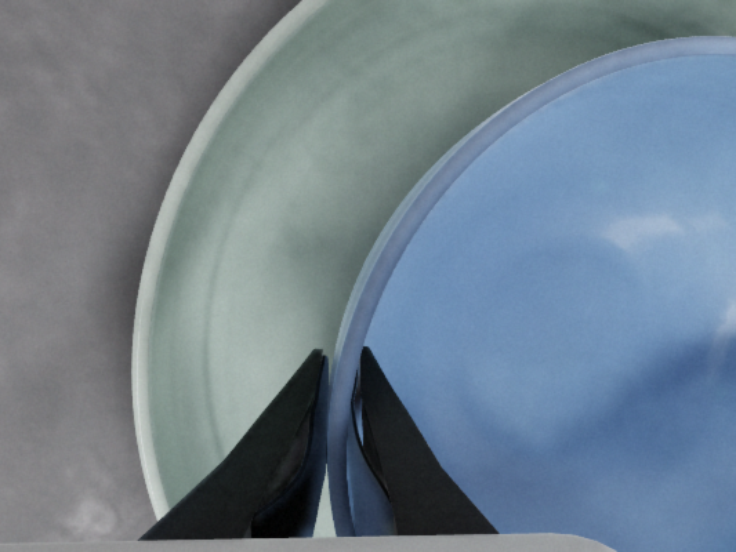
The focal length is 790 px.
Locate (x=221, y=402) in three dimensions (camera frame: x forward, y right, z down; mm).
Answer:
(179, -33, 29)

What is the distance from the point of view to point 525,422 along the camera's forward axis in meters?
0.193

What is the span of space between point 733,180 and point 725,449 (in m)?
0.068

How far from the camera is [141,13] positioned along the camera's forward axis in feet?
0.561

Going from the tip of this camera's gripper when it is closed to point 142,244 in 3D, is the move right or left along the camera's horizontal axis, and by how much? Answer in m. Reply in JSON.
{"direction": "left", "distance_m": 0.046}

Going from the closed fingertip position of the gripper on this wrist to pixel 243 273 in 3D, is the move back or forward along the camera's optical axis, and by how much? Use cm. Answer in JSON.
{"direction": "forward", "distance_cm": 2.9}

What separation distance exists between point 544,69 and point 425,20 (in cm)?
3.3

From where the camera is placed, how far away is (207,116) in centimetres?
15.0

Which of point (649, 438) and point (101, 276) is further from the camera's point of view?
point (649, 438)

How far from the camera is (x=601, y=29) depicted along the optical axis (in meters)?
0.193

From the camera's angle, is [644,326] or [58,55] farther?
[644,326]

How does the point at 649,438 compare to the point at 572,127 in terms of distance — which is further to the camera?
the point at 649,438

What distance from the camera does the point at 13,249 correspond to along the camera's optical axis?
17.1 centimetres

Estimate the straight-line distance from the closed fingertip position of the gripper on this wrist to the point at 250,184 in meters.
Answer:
0.051

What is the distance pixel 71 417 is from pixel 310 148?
0.267 ft

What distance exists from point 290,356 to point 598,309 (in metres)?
0.076

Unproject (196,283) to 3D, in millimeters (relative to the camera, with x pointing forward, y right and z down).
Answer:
(170, -37, 2)

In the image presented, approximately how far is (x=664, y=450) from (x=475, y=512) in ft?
0.374

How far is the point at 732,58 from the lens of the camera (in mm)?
133

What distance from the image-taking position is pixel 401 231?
4.78 inches

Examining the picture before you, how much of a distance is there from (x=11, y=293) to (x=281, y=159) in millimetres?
65

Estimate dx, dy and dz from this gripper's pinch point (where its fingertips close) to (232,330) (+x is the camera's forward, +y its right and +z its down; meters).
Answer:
(0.030, -0.026, -0.006)

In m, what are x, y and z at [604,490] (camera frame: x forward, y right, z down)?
(0.197, 0.059, 0.054)

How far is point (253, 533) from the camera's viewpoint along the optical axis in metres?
0.103

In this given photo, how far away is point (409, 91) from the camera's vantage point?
0.183 m
